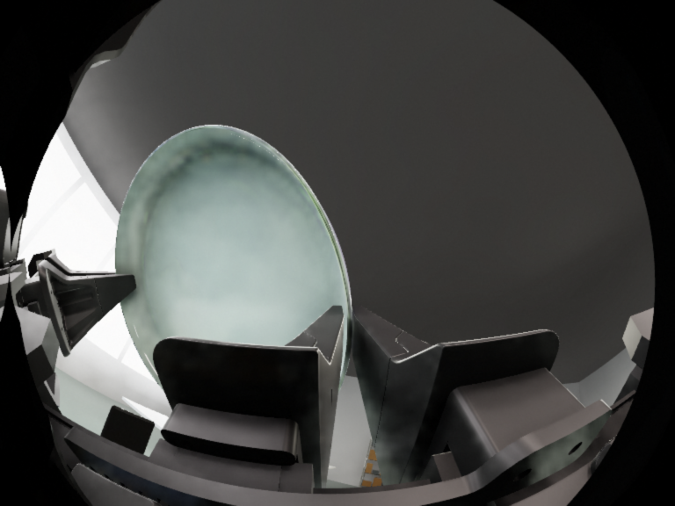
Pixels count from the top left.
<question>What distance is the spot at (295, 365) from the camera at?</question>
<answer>Approximately 3.6cm</answer>
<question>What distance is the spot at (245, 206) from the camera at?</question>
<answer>Approximately 13.0cm</answer>
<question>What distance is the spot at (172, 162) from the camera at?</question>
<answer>Approximately 13.9cm</answer>
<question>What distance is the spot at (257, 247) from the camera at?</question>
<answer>Approximately 12.9cm</answer>
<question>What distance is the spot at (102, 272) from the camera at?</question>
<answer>Approximately 14.6cm</answer>
